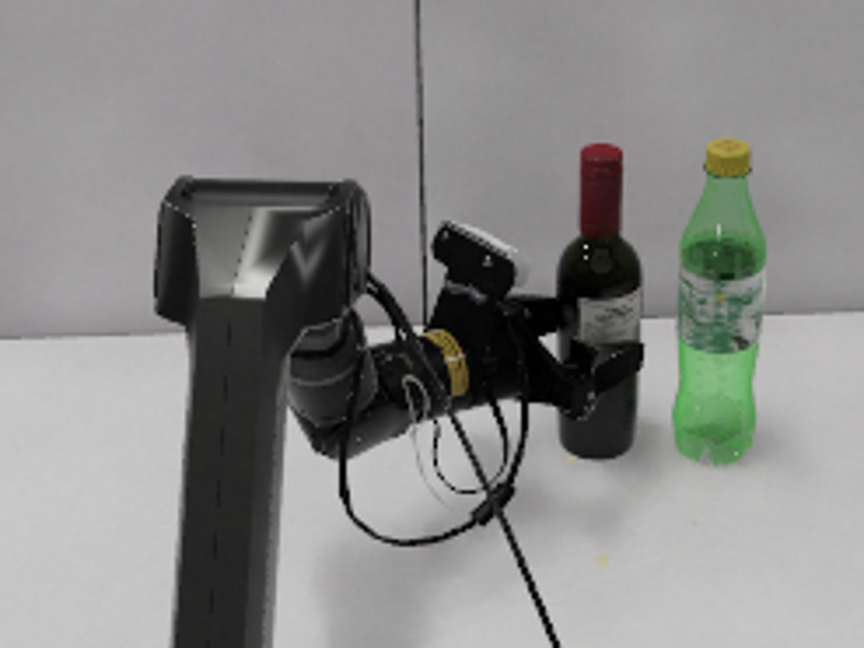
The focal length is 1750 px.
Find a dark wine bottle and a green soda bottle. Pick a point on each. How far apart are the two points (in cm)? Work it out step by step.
Dark wine bottle: at (592, 313), depth ~ 122.0 cm
Green soda bottle: at (718, 246), depth ~ 119.3 cm
Difference across the image ~ 9.7 cm
Depth difference = 122.0 - 119.3 = 2.7 cm
Total distance = sqrt(difference across the image**2 + depth difference**2) = sqrt(9.7**2 + 2.7**2) = 10.1 cm
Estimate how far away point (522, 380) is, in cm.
116.0
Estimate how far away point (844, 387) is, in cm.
137.5
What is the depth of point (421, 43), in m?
1.33
